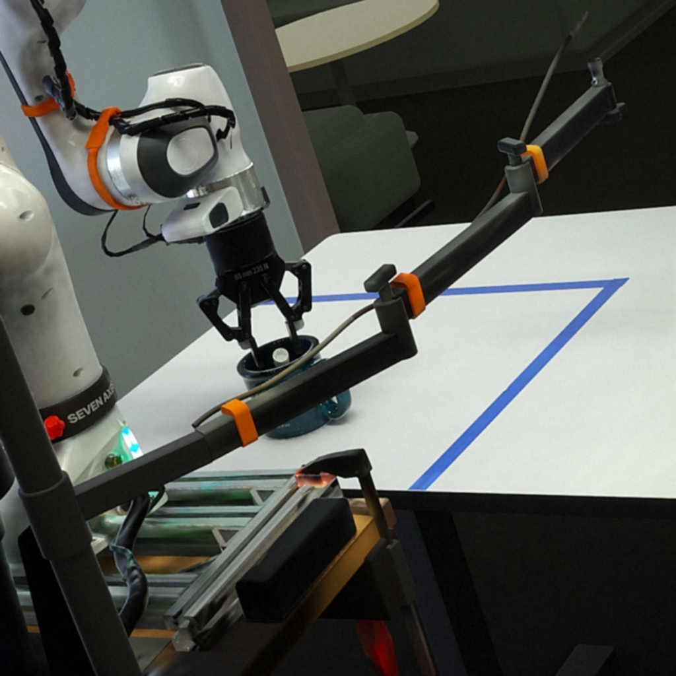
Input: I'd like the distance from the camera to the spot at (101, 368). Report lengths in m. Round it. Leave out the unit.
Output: 1.8
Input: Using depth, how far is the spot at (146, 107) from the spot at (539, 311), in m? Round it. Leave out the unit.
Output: 0.6
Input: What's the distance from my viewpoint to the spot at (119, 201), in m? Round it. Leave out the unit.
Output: 1.9
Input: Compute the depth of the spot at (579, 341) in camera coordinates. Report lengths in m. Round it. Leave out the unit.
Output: 2.0
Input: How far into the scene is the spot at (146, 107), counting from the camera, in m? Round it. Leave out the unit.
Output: 1.8
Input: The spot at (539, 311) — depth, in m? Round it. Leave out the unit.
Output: 2.2
